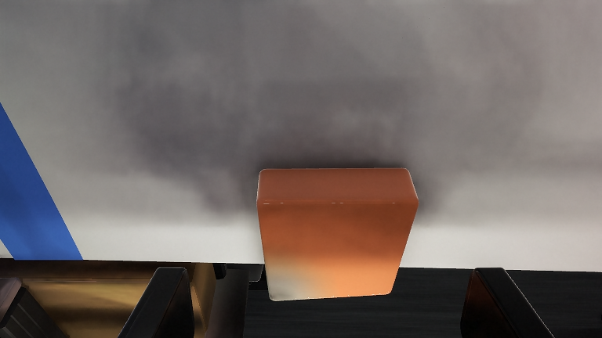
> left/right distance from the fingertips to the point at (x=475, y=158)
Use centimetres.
4.0 cm to the right
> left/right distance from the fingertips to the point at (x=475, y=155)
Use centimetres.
3.9 cm to the right
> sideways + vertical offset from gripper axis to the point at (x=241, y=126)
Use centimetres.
2.1 cm to the left; 4.2 cm up
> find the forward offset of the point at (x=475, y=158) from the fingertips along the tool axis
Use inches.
0.4 in
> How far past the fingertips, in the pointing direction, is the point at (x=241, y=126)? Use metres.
0.007 m
